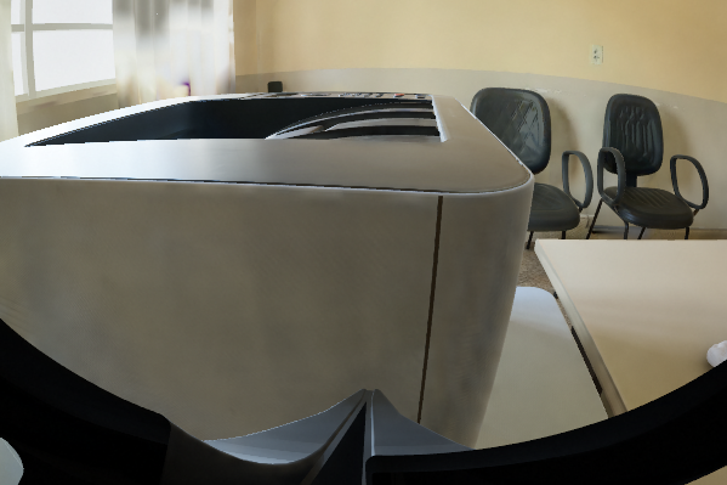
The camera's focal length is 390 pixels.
What about pixel <233, 264>, within 4 centimetres of the jaw tips? Reply YES or NO. -> NO.
How much reach is still needed along the approach axis to get level with pixel <220, 100>? Round it. -> Roughly 33 centimetres.
How far is pixel <257, 396> laterally from where the fingertips are? Round it. -> Left 4 centimetres.
Report pixel <257, 396>'s offset above or below the gripper's aim line in the end effector's frame. Round it. -> Down 2 centimetres.
left or right of the gripper, pixel <220, 100>? -> Left.
Depth to pixel <257, 396>, please. Round it. -> Roughly 12 centimetres.
